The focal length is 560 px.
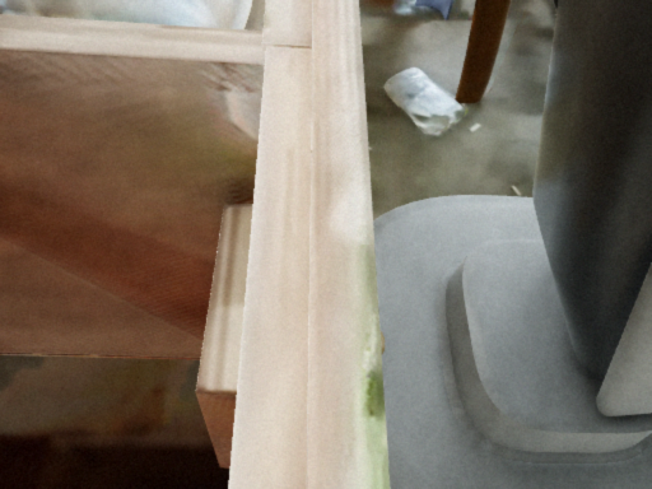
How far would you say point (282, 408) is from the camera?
13.7 cm

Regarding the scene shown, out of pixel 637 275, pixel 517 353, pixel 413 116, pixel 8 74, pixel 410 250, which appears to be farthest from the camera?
pixel 413 116

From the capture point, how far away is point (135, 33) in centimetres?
22.1

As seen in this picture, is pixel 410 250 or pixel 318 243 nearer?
pixel 318 243

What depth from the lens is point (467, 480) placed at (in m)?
0.602

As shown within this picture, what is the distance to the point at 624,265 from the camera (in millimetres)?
383

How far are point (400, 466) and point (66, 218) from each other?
45.8 centimetres

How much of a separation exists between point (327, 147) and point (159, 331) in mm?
280

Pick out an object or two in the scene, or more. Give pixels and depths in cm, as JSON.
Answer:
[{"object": "crumpled wrapper", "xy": [428, 98], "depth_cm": 129.9}]

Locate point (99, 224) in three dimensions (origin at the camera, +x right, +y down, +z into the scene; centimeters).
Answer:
(-12.3, -1.1, 30.4)

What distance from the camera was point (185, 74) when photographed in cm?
22.1

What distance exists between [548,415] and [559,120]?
1.103 feet

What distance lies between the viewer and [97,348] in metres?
0.440

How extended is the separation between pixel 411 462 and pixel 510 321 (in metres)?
0.190

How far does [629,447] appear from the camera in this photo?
0.624 m

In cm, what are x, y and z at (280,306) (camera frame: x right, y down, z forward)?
(-1.2, 1.7, 15.2)

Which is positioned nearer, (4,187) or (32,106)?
(32,106)

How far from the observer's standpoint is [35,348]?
0.438 meters
